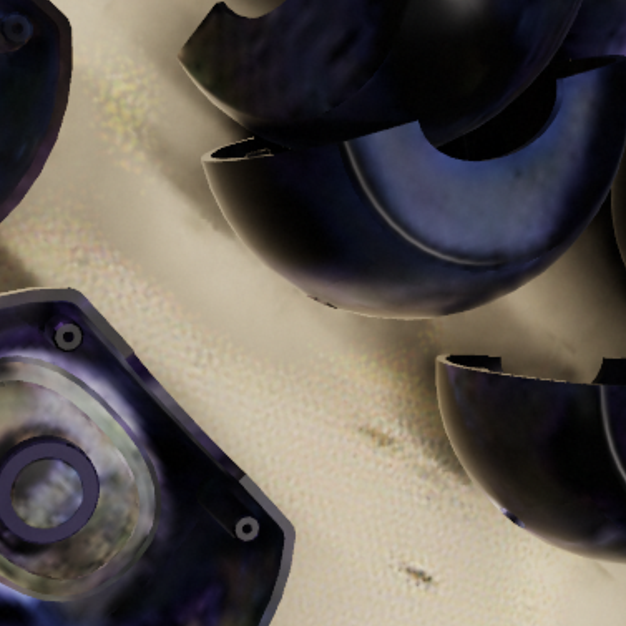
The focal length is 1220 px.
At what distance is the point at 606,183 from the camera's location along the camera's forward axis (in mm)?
231

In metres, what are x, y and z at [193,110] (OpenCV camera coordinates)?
(-0.025, -0.043, 0.256)

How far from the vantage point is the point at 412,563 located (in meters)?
0.29

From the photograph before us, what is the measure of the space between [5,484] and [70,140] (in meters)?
0.07

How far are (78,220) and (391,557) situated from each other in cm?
10.7

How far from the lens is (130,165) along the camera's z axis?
0.824ft

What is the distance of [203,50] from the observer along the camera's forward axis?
0.22 meters

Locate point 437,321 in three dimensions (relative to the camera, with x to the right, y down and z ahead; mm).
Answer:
(29, 2, 286)

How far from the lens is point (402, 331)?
0.925 ft

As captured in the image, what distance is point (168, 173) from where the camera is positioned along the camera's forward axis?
25.5cm

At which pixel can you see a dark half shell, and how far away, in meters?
(102,535), 0.237 meters

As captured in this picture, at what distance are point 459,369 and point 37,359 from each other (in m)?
0.09

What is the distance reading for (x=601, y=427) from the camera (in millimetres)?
235

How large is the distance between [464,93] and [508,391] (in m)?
0.06

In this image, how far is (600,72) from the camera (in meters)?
0.23
